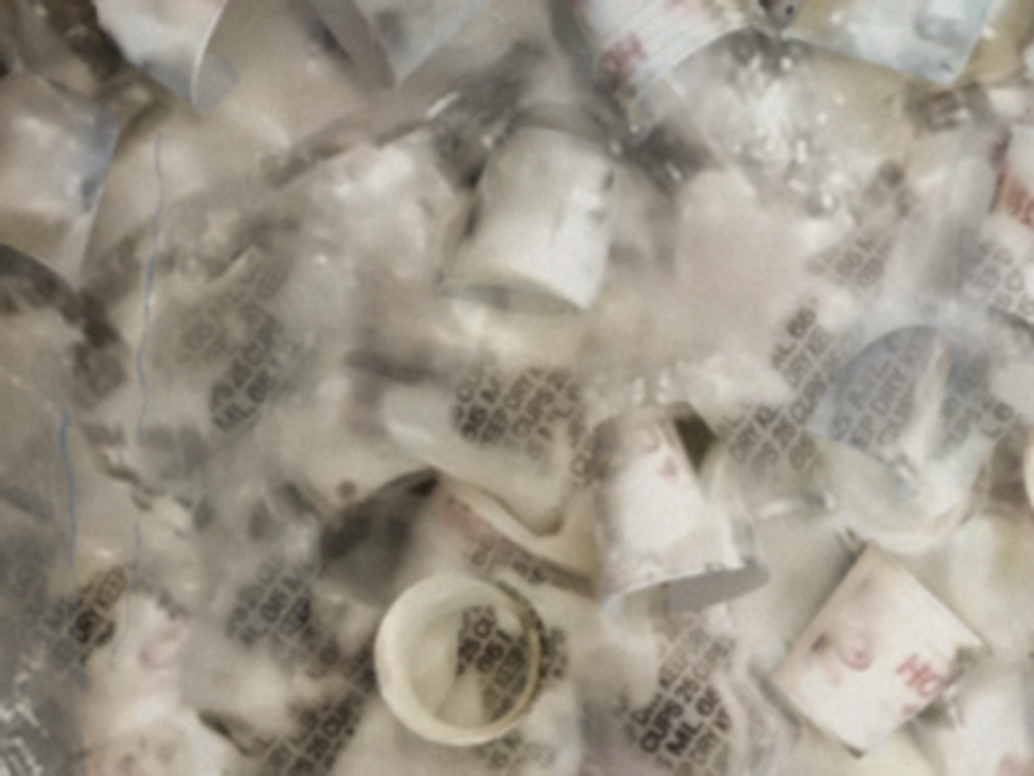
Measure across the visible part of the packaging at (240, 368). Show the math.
Physical span ≈ 16.6 cm
Edges: (212, 678), (261, 137)
Span in the image = √((261 - 212)² + (678 - 137)²) = 543 px
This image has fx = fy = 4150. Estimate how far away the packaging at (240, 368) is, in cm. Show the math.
Depth = focal length × physical span / span in the image = 4150 × 16.6 / 543 = 126.9 cm
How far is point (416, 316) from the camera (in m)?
1.299
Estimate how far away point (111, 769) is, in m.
1.292
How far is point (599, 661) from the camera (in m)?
1.308
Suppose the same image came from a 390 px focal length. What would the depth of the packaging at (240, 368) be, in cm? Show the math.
Depth = focal length × physical span / span in the image = 390 × 16.6 / 543 = 11.9 cm
